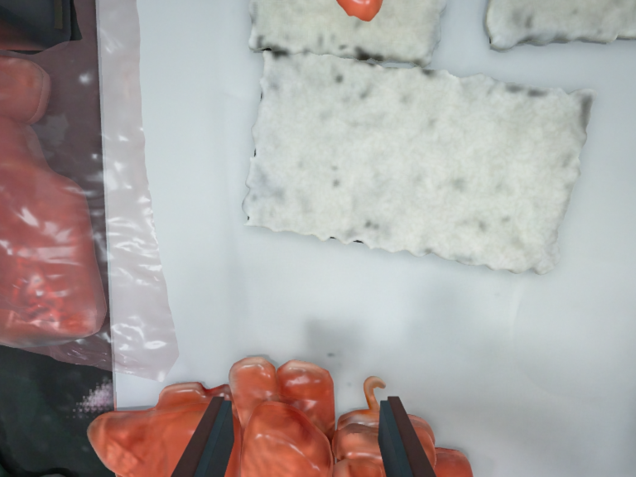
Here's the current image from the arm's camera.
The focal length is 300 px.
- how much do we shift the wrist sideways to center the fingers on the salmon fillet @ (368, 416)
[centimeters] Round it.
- Right by 4 cm.
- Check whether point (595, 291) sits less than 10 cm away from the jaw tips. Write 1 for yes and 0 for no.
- 0
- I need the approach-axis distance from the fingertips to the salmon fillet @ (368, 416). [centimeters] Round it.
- 6 cm.
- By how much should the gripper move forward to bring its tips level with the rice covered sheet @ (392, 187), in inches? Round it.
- 3 in.
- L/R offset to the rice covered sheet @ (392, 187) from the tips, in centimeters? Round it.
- Right by 5 cm.
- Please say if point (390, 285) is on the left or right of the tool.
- Right.
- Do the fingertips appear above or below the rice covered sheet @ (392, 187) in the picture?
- Below.
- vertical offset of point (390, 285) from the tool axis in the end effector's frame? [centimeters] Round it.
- Up by 2 cm.
